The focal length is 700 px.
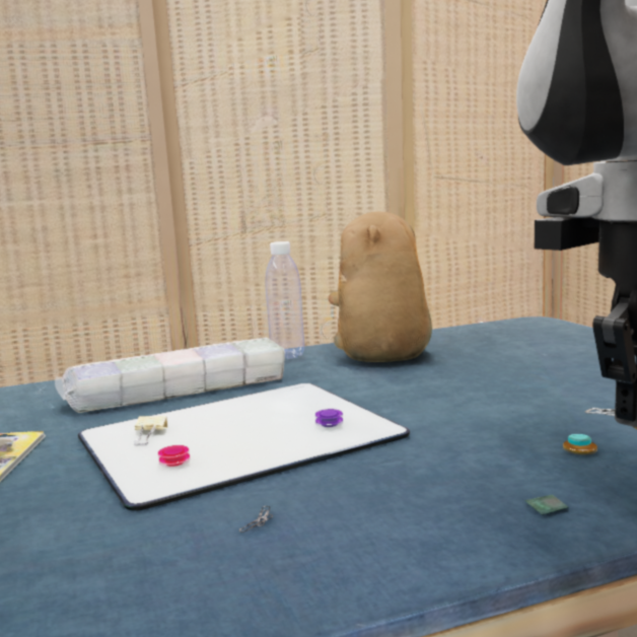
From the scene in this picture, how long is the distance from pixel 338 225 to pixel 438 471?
911mm

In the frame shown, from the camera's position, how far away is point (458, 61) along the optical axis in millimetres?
1511

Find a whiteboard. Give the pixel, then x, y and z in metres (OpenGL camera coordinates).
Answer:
(285, 416), at (-0.038, -0.112, -0.797)

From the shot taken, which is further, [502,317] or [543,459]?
[502,317]

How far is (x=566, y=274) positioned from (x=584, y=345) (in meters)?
0.73

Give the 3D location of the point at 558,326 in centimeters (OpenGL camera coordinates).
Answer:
(40.8, -1.3, -119.7)

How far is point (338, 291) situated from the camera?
1.01 metres

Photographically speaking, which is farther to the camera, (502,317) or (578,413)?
(502,317)

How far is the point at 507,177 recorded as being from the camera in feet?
5.41

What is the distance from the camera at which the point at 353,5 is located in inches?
55.03

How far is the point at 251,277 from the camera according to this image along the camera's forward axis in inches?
60.31

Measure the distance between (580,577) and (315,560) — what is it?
184 mm

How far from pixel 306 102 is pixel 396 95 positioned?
18.4 centimetres

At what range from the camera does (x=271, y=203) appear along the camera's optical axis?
1494 mm

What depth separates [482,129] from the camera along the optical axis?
1.58 m

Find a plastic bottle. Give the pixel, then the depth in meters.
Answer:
(287, 283), 1.042 meters

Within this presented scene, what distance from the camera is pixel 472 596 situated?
457mm

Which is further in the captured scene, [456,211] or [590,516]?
[456,211]

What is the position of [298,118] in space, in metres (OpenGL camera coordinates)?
(-0.042, 0.419, -1.453)

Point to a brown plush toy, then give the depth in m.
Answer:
(366, 302), 0.968 m
